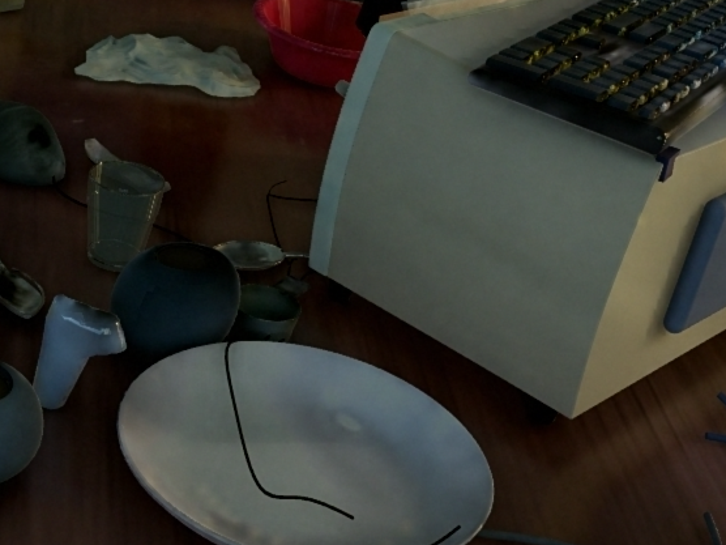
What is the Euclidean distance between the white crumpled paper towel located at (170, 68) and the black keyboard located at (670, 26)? 0.481 meters
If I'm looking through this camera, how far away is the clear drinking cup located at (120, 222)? 1.119 meters
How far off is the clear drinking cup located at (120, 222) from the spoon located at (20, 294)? 0.083 meters
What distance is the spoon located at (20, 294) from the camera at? 1.088 meters
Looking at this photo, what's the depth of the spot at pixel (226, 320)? 1.036 meters
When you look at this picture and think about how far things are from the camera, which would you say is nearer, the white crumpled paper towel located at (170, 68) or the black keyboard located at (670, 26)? the black keyboard
